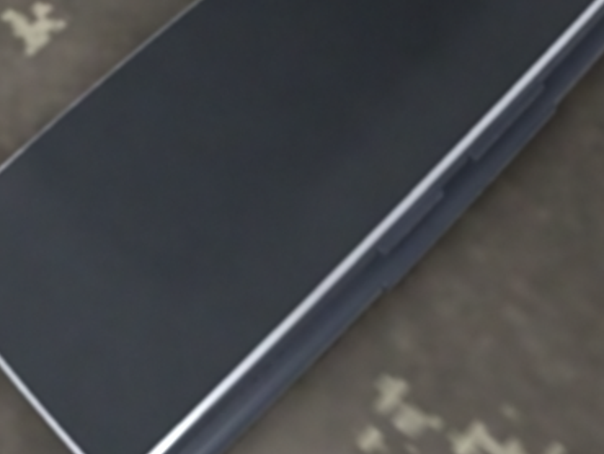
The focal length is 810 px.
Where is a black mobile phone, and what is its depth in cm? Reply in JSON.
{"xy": [168, 284], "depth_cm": 16.1}
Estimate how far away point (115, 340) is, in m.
0.16
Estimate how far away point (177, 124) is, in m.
0.18
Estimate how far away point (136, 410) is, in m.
0.15
